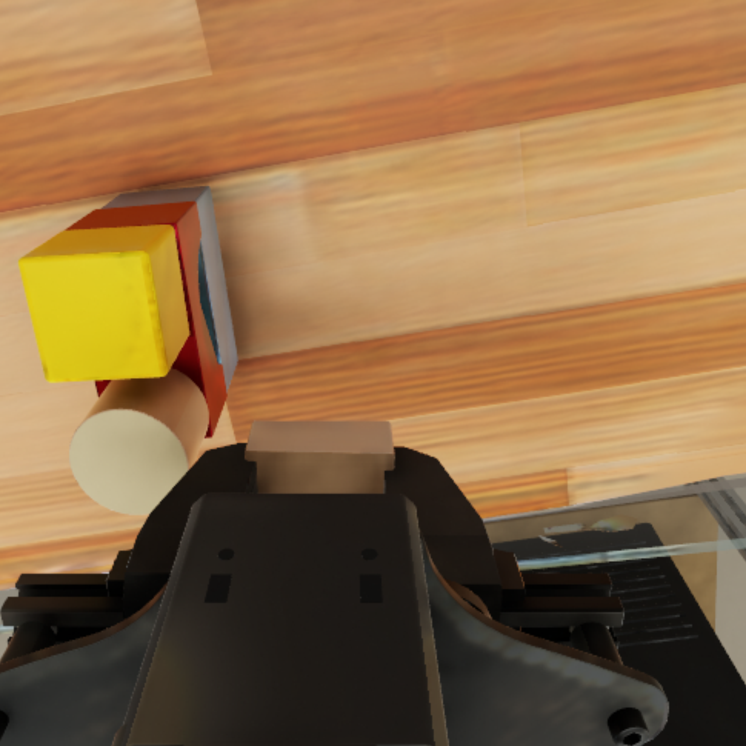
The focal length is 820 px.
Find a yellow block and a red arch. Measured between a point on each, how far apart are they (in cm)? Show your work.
Yellow block: pixel (91, 334), depth ≈ 18.3 cm
Red arch: pixel (197, 360), depth ≈ 21.7 cm
Difference in the image plane ≈ 1.8 cm
Depth difference = 21.7 − 18.3 = 3.4 cm
Total distance = √(difference in the image plane² + depth difference²) = √(1.8² + 3.4²) = 3.8 cm
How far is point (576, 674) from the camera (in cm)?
11.3
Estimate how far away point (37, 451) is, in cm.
29.7
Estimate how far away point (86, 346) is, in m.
0.185
